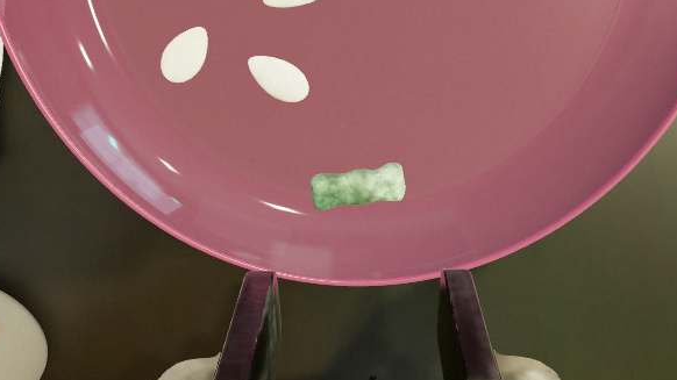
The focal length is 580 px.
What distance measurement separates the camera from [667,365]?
0.747 feet

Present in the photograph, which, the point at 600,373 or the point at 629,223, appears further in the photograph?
the point at 600,373

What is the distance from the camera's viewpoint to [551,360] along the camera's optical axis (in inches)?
8.99

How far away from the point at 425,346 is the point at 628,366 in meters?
0.083

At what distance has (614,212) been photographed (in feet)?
0.641

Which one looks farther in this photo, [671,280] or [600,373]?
[600,373]

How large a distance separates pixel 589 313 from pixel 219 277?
5.49 inches

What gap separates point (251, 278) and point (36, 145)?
0.102 meters

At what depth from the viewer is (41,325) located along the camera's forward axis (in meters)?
0.227

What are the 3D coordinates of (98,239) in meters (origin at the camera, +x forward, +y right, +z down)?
(0.207, -0.084, 0.018)

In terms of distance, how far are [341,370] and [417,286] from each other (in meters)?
0.051

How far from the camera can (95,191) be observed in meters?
0.198

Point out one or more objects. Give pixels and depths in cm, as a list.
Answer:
- green sweet (392, 181): 18.1 cm

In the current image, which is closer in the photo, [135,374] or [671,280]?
[671,280]

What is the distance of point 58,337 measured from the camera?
0.229 metres

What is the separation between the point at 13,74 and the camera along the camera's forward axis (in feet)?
0.589

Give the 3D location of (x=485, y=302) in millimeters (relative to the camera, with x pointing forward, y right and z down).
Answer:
(215, 55, 42)

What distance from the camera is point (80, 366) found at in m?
0.236
